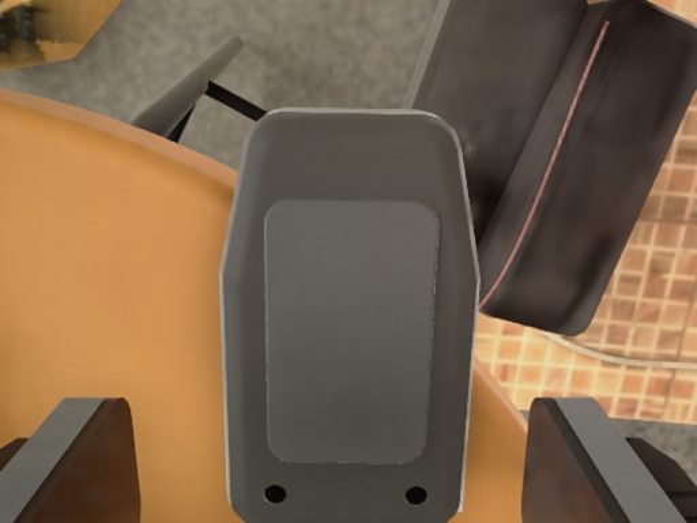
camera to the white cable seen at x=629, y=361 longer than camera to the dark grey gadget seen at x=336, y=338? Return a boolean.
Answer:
true
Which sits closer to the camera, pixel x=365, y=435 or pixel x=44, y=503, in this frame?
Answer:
pixel x=44, y=503
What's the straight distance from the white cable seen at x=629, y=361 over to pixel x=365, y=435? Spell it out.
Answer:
nine hundred forty-four millimetres
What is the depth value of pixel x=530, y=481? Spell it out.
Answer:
eighty-six millimetres
